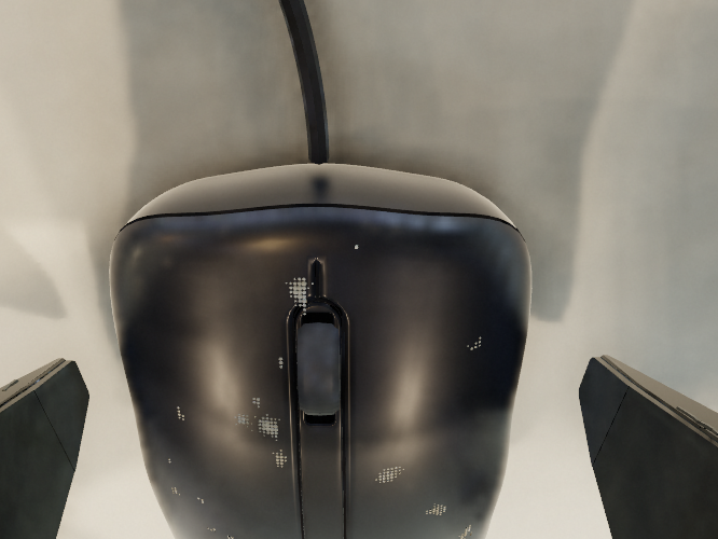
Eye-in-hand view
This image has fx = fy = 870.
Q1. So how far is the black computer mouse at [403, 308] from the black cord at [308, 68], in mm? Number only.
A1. 35

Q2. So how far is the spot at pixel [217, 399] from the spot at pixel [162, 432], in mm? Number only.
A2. 14

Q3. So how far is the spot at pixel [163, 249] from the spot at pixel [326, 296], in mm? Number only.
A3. 23

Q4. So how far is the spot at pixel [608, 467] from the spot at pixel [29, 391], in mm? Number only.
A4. 90

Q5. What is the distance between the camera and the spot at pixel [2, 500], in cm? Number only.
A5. 11.8

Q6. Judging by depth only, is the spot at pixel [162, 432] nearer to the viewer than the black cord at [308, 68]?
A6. No

